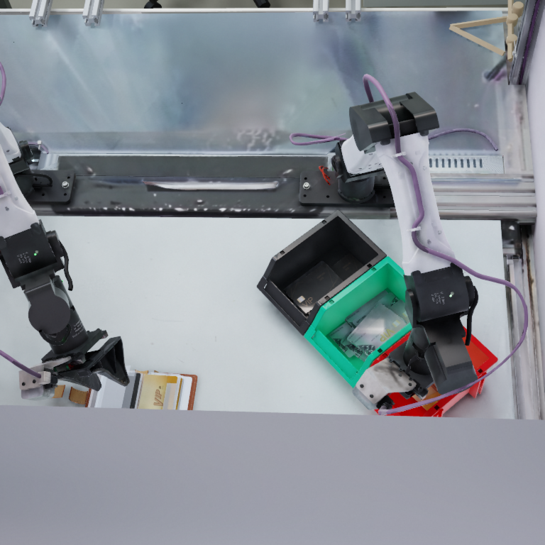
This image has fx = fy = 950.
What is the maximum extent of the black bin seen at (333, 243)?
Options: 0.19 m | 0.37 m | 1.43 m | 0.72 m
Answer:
0.19 m
